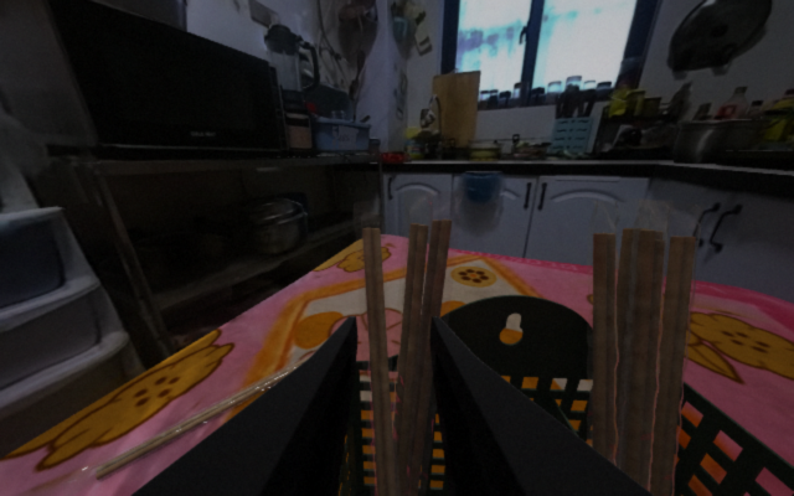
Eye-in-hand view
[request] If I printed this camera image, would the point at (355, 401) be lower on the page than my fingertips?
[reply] yes
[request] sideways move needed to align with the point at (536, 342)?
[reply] 76 mm to the right
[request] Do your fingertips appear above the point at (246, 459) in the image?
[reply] yes
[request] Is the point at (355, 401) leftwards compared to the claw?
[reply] yes
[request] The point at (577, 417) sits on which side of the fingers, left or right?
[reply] right
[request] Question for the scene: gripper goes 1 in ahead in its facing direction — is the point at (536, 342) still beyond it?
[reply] no
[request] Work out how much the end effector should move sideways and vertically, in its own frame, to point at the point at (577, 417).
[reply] 108 mm to the right / 77 mm down
